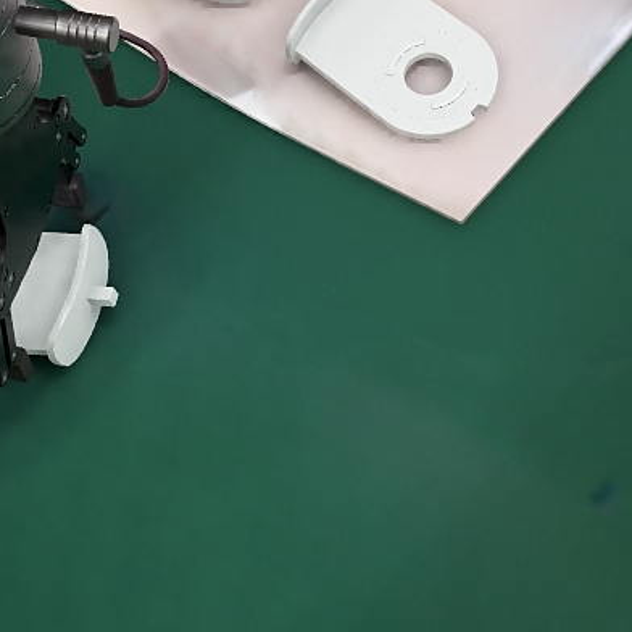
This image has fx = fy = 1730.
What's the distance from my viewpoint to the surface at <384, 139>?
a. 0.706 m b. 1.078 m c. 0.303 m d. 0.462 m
a
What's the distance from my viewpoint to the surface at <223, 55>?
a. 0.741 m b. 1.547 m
a
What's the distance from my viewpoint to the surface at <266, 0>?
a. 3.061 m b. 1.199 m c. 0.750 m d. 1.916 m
c
